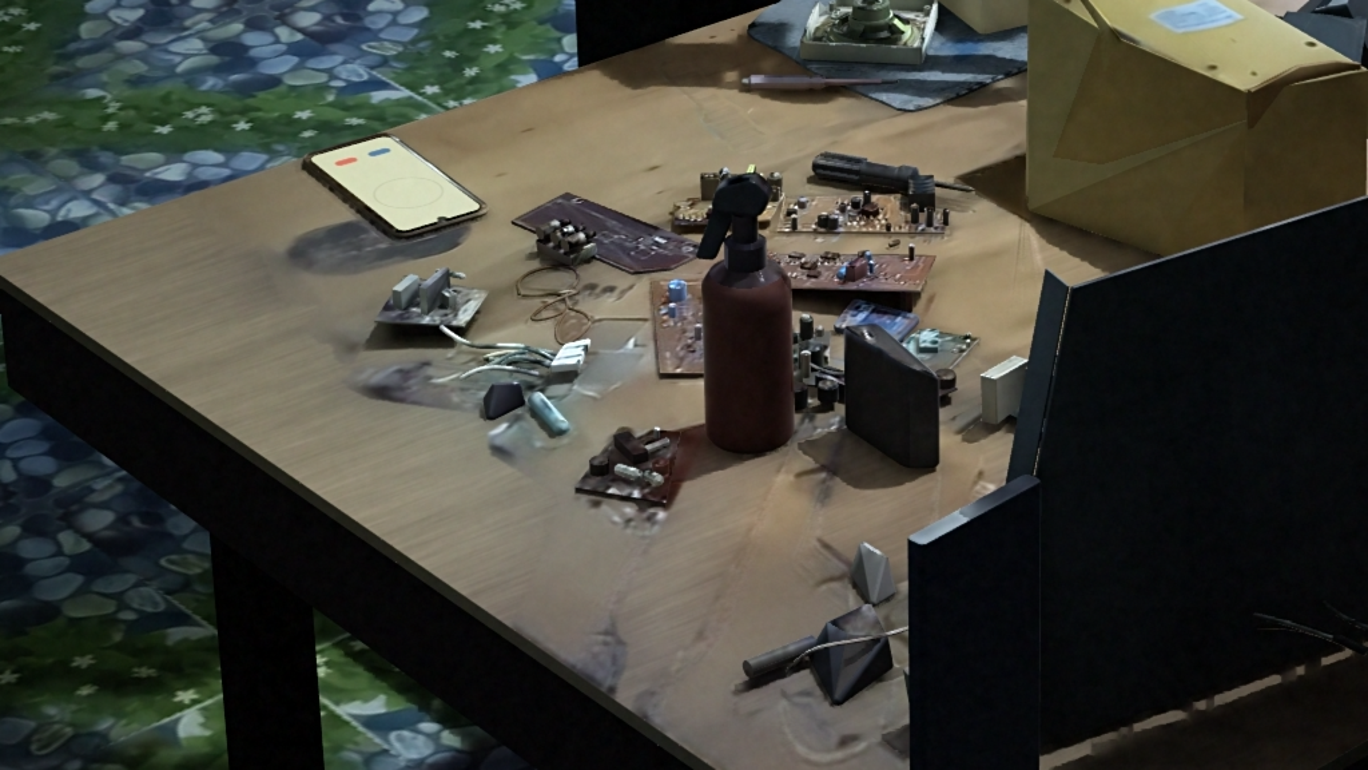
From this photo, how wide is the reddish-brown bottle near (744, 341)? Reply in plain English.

0.06 meters

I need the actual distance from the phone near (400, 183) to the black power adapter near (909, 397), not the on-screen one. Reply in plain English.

Estimated: 0.59 meters.

